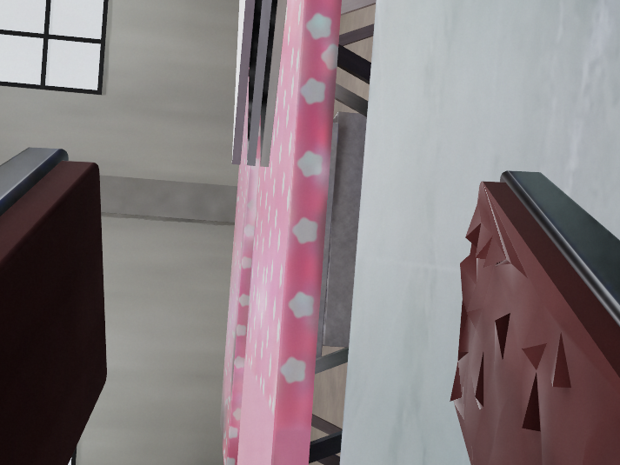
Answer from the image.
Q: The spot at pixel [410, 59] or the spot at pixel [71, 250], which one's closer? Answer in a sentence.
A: The spot at pixel [71, 250] is closer to the camera.
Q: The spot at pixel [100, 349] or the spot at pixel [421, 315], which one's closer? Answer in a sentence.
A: The spot at pixel [100, 349] is closer to the camera.
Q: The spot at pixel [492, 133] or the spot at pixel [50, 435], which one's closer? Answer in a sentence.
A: The spot at pixel [50, 435] is closer to the camera.
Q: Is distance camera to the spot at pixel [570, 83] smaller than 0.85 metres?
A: yes
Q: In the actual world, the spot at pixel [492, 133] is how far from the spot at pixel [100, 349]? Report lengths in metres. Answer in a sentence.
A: That's roughly 0.563 metres.
